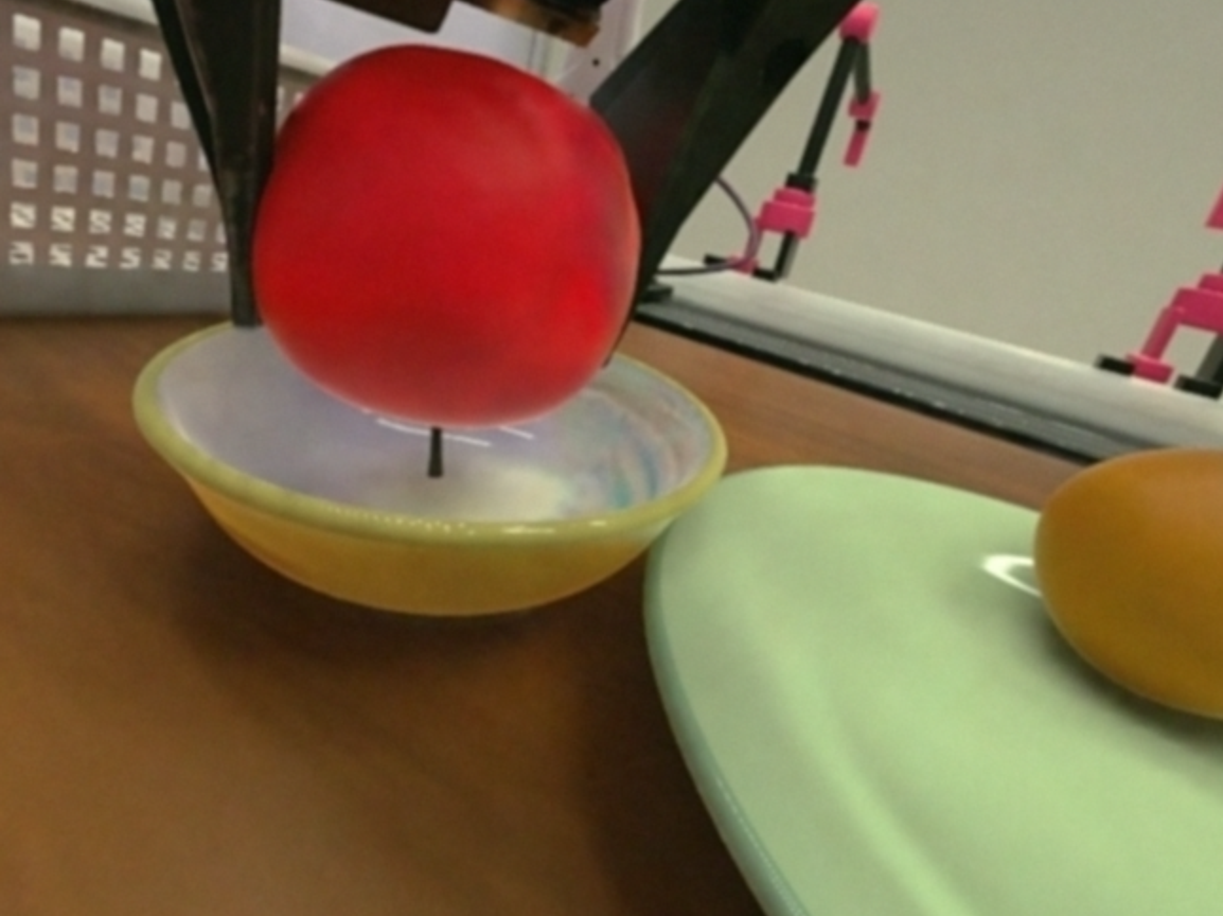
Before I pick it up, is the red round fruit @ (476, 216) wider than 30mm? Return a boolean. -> true
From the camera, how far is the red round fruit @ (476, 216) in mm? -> 95mm
